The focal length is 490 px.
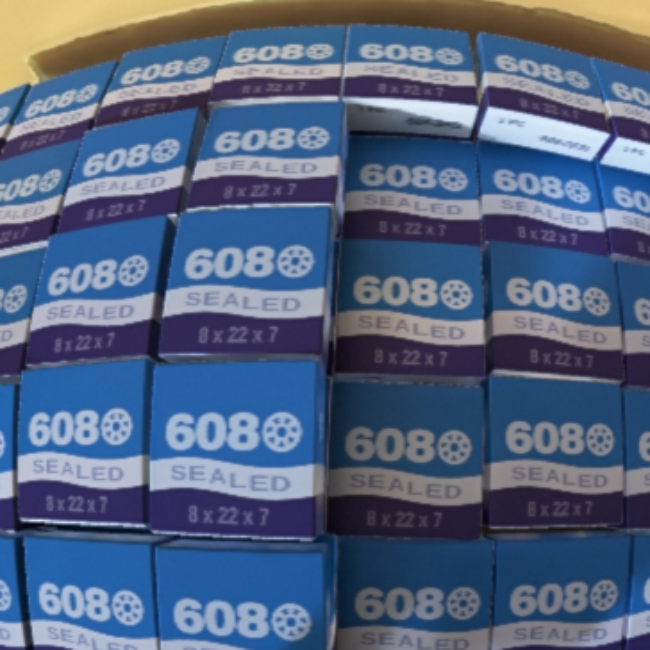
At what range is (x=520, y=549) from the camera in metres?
0.096

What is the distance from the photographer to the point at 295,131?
0.394 ft

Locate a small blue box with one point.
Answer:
(145, 166)

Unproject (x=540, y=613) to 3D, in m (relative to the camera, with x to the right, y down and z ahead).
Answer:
(0.050, 0.064, 0.091)

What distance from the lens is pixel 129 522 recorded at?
0.092 m

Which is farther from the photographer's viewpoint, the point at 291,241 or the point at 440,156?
the point at 440,156

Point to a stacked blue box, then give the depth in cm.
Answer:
(72, 618), 8.6 cm

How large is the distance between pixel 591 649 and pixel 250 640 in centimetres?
8.2

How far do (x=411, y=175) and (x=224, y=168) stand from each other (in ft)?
0.160

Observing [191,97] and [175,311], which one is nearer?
[175,311]

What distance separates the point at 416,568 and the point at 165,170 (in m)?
0.113

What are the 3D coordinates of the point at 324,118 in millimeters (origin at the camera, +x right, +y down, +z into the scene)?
(-1, -54, 121)

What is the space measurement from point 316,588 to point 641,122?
15.1 cm

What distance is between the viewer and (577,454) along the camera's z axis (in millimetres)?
103

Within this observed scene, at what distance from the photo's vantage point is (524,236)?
0.400 feet

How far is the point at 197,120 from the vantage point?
12.4 centimetres

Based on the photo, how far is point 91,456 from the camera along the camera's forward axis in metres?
0.096

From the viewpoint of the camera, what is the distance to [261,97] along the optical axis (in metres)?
0.126

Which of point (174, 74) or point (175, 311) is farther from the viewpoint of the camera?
point (174, 74)
